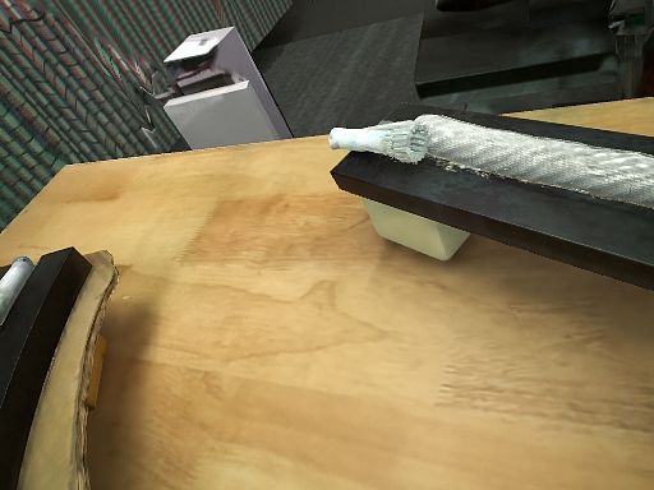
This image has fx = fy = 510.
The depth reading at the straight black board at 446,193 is 0.24 metres.
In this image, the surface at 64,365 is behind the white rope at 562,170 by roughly 0.07 metres.
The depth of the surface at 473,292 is 0.27 metres.
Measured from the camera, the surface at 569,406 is 0.21 metres away.
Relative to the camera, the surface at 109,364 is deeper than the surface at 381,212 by 0.04 metres.
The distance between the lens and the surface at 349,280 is 0.31 metres.
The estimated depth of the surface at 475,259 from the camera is 0.28 metres.
